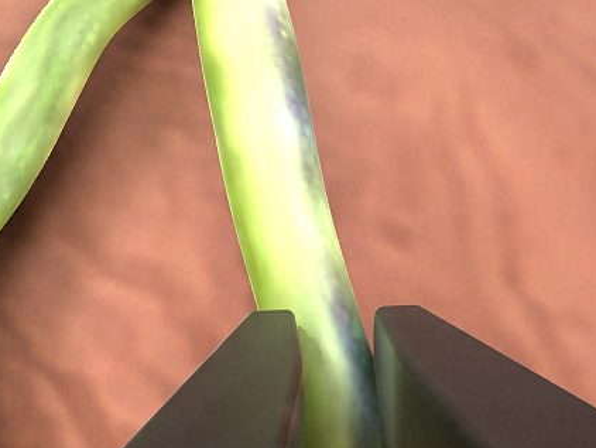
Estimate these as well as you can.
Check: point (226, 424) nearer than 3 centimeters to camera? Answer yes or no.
No.
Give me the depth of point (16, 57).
15.3 centimeters.
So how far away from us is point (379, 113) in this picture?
16.0 centimeters.
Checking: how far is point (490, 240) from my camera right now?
15.1 centimeters.
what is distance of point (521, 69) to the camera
16.2 centimeters.
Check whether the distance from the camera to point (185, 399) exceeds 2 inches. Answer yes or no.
Yes.
